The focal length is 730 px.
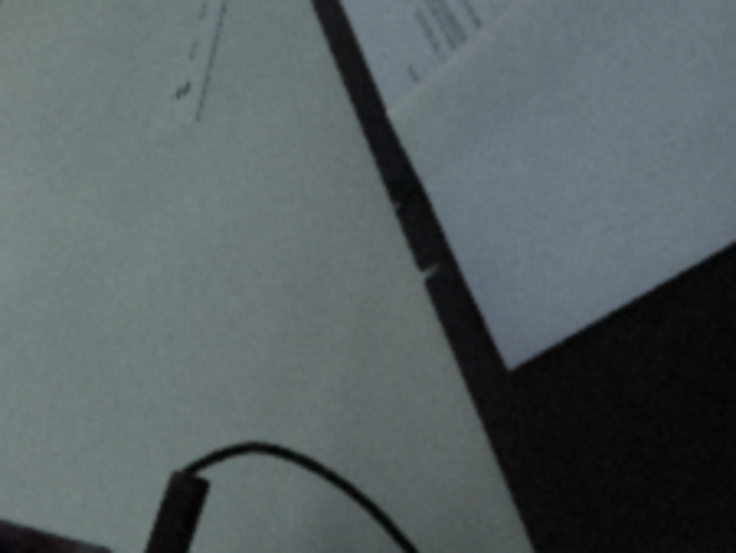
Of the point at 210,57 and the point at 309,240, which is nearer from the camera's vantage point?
the point at 309,240

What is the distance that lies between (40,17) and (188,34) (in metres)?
0.427

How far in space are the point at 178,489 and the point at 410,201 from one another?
0.775 feet

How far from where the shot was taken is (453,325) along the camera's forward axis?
1.245ft

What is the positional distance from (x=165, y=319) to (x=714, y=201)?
0.358 meters

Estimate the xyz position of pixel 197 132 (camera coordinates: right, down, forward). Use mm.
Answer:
(-143, -115, 620)

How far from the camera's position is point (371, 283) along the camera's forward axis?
42.9 centimetres

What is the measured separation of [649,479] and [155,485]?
12.05 inches

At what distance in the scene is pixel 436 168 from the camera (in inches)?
16.76

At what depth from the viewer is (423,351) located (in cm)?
38.5

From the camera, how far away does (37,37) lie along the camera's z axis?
98.2cm

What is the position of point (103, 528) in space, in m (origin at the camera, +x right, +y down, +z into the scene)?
(-0.187, 0.176, 0.475)

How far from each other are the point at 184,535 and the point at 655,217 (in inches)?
9.23

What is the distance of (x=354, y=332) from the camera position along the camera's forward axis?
41.9 cm

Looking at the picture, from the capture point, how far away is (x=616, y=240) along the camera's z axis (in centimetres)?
34.6

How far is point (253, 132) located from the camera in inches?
22.38

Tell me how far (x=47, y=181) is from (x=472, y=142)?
53.7 centimetres

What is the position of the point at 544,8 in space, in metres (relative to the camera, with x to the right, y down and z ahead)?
(0.083, -0.130, 0.421)

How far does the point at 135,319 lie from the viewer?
56.1 centimetres
